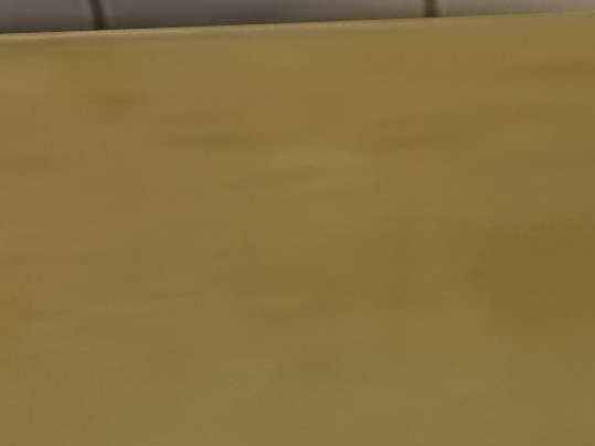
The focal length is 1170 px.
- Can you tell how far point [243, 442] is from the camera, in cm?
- 27.6 centimeters
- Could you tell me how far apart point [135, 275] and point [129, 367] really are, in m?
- 0.030 meters
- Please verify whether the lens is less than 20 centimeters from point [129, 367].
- no
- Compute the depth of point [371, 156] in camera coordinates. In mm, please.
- 340 millimeters
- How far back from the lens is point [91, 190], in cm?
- 33.5 centimeters
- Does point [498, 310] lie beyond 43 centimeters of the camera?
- no
